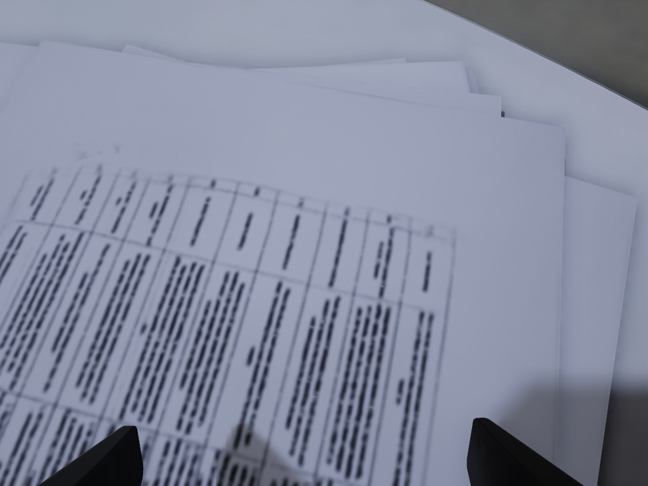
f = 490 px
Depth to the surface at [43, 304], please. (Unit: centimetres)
15.9
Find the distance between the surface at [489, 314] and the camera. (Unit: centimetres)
15.7
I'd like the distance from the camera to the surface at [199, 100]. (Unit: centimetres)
19.2
